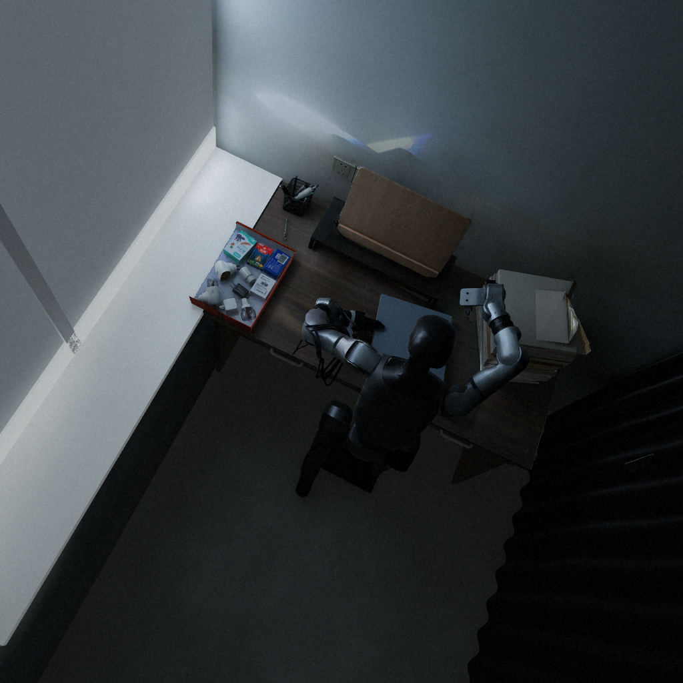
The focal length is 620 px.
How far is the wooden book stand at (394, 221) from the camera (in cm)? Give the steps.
Real span ≈ 37.3 cm
Opposite edges: (347, 198), (453, 251)
Span in pixels = √((453 − 347)² + (251 − 198)²) = 119 px
Distance from the camera = focal length × real span / span in pixels = 620 × 37.3 / 119 = 194.3 cm
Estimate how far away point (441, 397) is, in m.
1.599
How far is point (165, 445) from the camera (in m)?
2.384
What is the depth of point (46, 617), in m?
1.838
